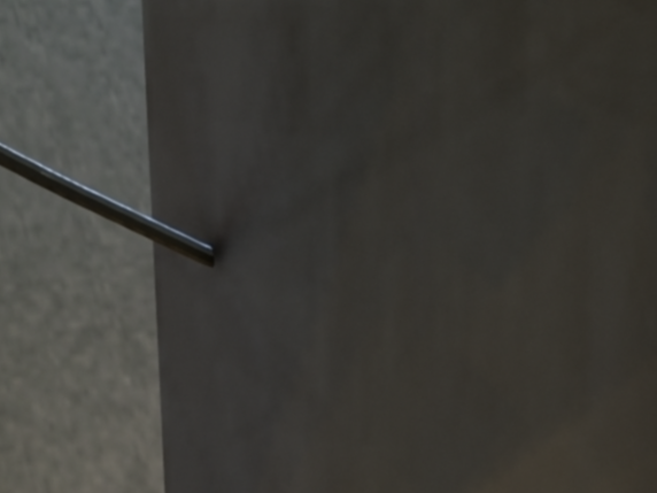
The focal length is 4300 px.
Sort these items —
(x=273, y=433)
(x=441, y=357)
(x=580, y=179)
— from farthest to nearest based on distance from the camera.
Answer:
(x=273, y=433) > (x=441, y=357) > (x=580, y=179)

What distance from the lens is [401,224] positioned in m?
0.858

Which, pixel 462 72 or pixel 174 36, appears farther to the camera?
pixel 174 36

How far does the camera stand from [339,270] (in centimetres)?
89.9

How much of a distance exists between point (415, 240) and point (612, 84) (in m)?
0.116

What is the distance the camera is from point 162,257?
40.00 inches

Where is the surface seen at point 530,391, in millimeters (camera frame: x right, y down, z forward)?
(38, 27, 810)

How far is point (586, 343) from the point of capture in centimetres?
77.9

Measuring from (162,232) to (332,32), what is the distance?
0.112m

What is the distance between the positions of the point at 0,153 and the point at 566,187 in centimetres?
21.1

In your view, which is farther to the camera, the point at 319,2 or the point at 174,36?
the point at 174,36

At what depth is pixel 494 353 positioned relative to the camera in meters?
0.823

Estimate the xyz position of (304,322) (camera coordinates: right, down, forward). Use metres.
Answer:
(-0.005, 0.016, 0.927)

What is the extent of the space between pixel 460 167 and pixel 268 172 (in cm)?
11.5

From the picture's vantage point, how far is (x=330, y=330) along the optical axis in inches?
35.90

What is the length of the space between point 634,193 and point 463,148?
0.257ft

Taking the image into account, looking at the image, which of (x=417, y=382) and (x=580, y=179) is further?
(x=417, y=382)

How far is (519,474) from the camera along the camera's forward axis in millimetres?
824

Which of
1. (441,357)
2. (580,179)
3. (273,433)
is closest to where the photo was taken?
(580,179)

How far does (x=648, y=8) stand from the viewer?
72.3 centimetres

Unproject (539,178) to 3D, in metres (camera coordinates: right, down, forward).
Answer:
(0.038, -0.012, 0.784)

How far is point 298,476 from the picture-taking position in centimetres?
95.2

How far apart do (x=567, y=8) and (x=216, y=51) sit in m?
0.202
